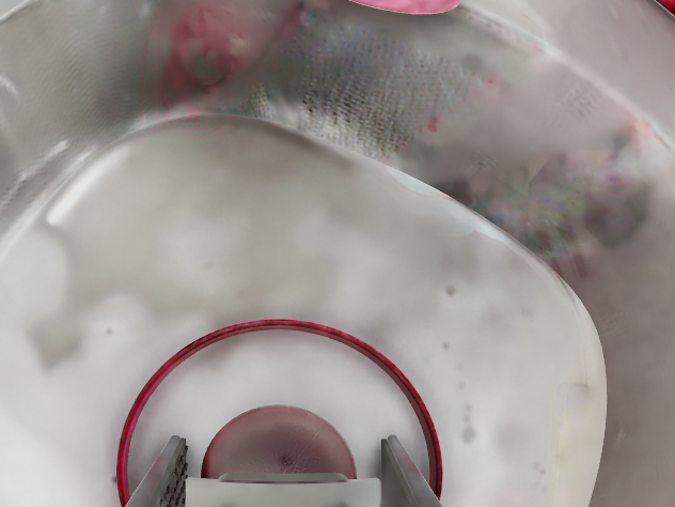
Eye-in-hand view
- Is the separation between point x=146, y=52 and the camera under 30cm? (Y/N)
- Y
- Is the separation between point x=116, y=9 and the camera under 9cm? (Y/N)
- N
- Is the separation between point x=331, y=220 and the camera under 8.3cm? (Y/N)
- N
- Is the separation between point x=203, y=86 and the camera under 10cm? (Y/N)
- N
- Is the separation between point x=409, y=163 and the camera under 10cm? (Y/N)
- N
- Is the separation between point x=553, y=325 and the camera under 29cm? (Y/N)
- Y
